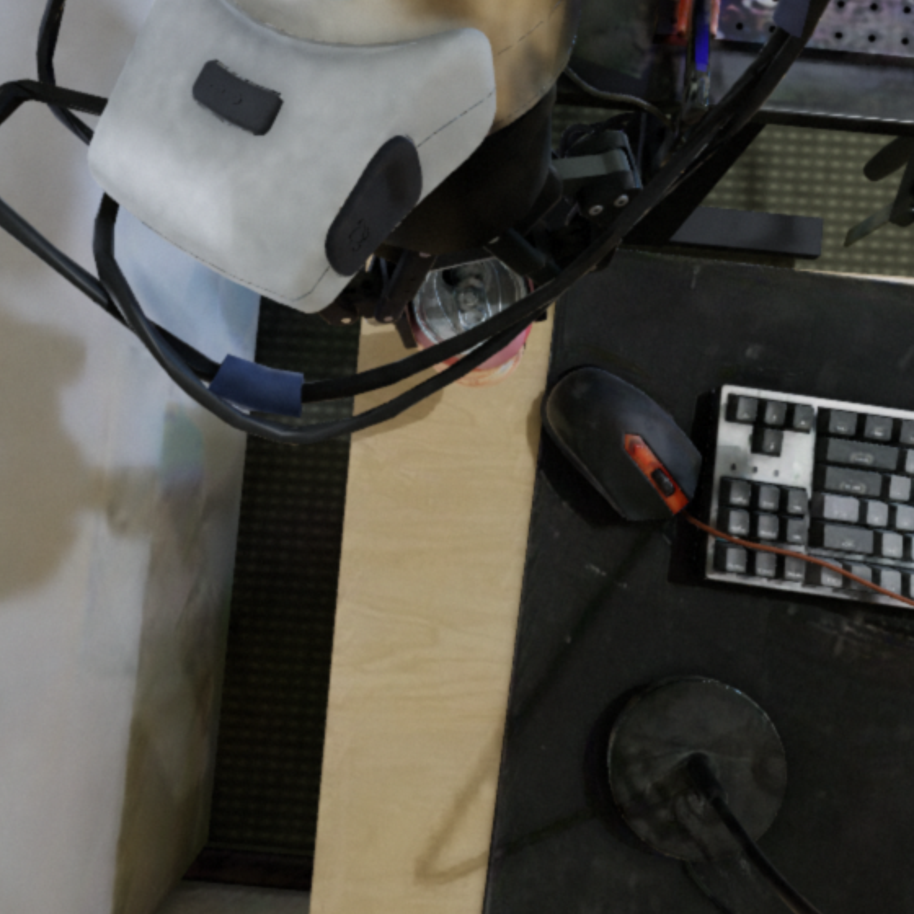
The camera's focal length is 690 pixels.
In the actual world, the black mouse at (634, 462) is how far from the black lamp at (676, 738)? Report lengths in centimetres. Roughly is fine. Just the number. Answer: 18
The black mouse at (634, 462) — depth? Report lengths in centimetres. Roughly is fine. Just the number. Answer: 44
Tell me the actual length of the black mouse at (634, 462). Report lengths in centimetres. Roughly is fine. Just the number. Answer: 12
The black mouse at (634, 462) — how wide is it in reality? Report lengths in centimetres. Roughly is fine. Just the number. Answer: 7
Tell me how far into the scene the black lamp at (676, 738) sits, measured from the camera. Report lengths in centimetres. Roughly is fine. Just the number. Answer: 45
